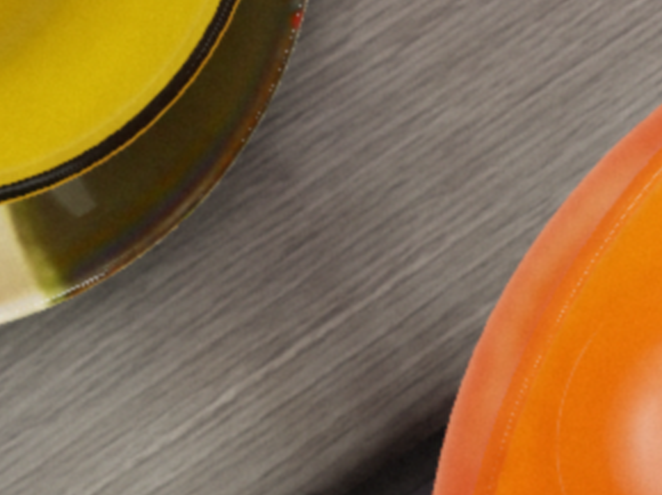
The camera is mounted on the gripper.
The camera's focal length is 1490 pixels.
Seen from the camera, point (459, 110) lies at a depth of 30.6cm.
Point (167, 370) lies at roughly 29.5cm from the camera.
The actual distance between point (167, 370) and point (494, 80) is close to 8.9cm.
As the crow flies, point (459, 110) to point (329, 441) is 7.3cm.
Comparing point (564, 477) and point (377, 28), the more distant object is point (377, 28).
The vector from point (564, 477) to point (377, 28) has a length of 13.5cm.
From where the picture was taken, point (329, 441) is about 30.9cm away.
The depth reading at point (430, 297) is 31.1cm.
